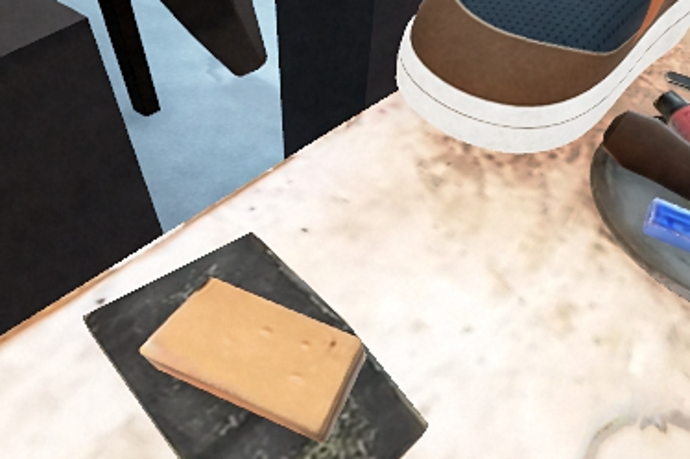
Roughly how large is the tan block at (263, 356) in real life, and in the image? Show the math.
Physical size ≈ 6.3 cm
Opposite edges: (173, 315), (348, 394)
Apparent size = √((348 − 173)² + (394 − 315)²) = 192 px
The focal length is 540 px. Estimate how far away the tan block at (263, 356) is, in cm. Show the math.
Depth = focal length × physical size / apparent size = 540 × 6.3 / 192 = 17.7 cm
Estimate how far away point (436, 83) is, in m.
0.26
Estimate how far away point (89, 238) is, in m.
0.40
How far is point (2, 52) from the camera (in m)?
0.28
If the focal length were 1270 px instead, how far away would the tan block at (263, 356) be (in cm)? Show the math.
Depth = focal length × physical size / apparent size = 1270 × 6.3 / 192 = 41.7 cm
